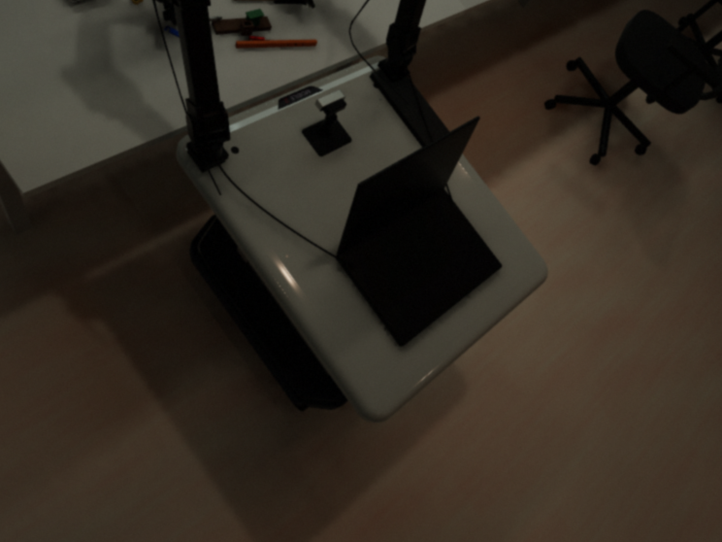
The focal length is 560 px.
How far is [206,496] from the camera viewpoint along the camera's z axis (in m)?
1.722

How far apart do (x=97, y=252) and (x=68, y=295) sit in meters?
0.171

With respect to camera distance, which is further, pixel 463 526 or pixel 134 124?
pixel 463 526

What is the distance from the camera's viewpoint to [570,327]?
8.120 feet

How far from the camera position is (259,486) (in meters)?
1.788

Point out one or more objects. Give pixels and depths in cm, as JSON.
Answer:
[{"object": "dark brown wooden beam", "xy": [221, 26], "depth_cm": 141.5}, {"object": "laptop", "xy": [405, 257], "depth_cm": 136.5}, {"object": "orange wooden bar", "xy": [253, 45], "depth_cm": 143.4}]

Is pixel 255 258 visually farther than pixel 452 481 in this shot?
No

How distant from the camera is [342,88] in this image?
150.2 cm

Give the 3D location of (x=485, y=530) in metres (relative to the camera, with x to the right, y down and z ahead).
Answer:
(0.444, 0.925, 2.011)

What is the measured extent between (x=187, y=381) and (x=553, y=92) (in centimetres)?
236.0

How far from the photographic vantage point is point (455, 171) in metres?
1.547

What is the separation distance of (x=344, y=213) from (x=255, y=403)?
828 millimetres

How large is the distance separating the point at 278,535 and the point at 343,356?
849 millimetres

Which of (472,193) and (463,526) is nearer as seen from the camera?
(472,193)

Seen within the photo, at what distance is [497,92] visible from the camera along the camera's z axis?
2831mm

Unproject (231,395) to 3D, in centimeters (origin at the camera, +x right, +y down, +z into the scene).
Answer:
(-42.7, 41.1, 185.2)

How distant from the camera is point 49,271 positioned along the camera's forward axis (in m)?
1.780

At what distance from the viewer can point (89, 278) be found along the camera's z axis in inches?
71.57
